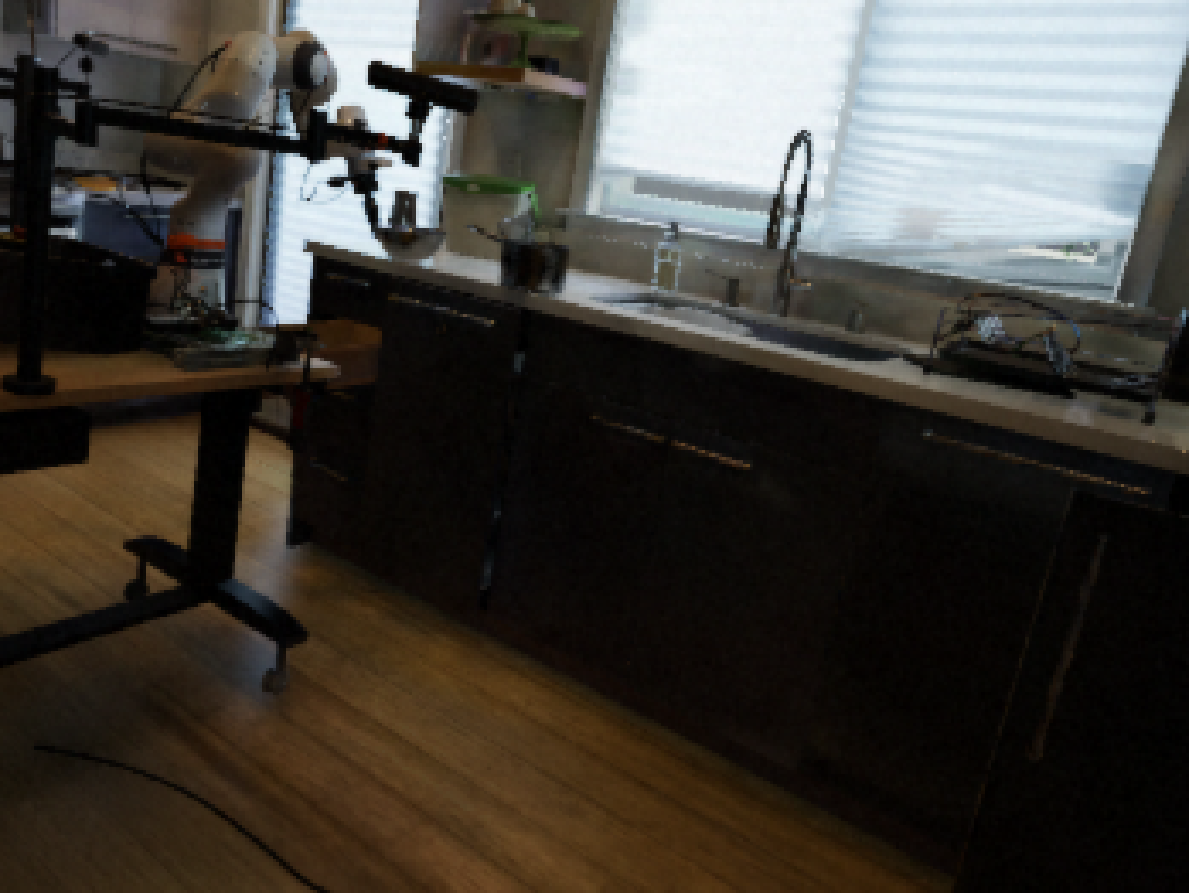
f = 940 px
Query: What's your best estimate of how long the dark kitchen cabinet @ (587, 540) is? Tell me briefly.
Result: I make the dark kitchen cabinet @ (587, 540) about 0.62 metres.
Query: What's the actual width of the cabinet door @ (754, 560)? Tell me briefly.
Result: Maybe 0.40 metres.
Query: What depth does the camera see the dark kitchen cabinet @ (587, 540) at? Tell me briefly.
Result: 2.12 metres or so.
